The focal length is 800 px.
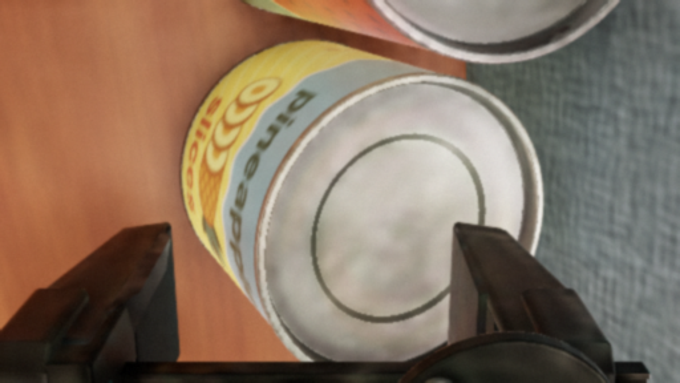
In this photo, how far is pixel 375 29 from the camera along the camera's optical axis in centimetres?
12.8

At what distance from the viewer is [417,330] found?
173 millimetres

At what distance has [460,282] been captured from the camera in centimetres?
14.0

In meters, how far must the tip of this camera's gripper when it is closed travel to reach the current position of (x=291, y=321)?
0.010

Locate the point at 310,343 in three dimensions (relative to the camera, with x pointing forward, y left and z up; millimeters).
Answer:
(162, 6, -31)

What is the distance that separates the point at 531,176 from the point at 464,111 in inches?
0.88

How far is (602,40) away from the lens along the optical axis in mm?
171

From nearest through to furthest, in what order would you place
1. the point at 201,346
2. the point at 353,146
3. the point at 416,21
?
the point at 416,21 → the point at 353,146 → the point at 201,346

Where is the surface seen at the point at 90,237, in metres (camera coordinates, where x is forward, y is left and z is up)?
(0.190, 0.059, -0.011)

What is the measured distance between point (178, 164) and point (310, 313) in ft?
0.187

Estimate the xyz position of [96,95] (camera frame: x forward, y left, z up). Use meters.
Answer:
(0.181, 0.055, 0.022)

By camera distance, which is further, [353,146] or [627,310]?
[627,310]

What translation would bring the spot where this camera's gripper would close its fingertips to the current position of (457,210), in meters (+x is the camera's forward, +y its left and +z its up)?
(0.014, -0.030, 0.013)

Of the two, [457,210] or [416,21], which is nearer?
[416,21]

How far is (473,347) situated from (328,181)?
63 millimetres

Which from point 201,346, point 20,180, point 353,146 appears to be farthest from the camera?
point 201,346

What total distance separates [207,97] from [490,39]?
84 millimetres

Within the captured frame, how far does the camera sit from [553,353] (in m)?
0.096

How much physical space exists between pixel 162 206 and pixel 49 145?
0.030m

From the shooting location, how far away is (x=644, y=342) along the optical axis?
0.597ft

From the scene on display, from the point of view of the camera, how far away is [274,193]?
0.473 feet

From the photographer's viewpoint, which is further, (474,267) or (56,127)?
(56,127)

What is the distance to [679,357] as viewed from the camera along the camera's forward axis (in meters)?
0.173

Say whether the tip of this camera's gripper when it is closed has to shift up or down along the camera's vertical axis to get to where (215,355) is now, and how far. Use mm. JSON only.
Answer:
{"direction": "down", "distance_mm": 26}

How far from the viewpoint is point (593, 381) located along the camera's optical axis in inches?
3.83

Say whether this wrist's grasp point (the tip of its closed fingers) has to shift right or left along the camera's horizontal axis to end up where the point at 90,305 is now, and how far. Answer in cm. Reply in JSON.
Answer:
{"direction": "left", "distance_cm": 3.2}

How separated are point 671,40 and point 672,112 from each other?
0.047 ft
